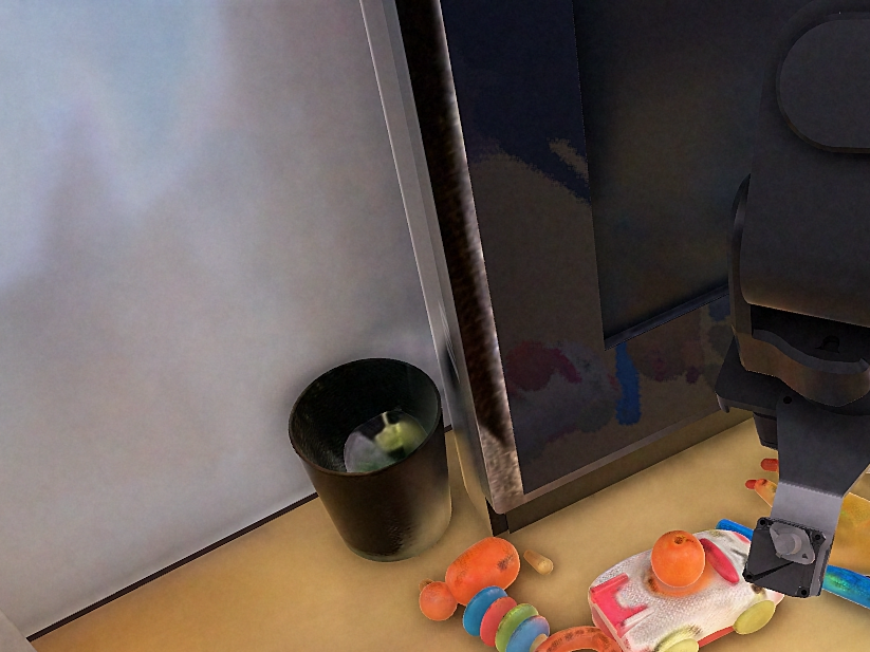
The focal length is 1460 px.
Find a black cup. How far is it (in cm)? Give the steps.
Pixel: (318, 424)
Edge pixels: (339, 365), (429, 547)
Apparent span = sqrt((429 - 339)**2 + (547 - 365)**2) = 203 px
Physical span ~ 11.1 cm
Depth = focal length * physical span / apparent span = 1460 * 11.1 / 203 = 79.8 cm
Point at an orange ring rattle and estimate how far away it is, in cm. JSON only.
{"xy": [465, 582], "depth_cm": 75.5}
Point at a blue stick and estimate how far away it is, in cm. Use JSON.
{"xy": [869, 589], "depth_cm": 73.3}
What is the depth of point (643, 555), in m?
0.74
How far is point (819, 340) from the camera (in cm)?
53.0
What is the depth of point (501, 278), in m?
0.65
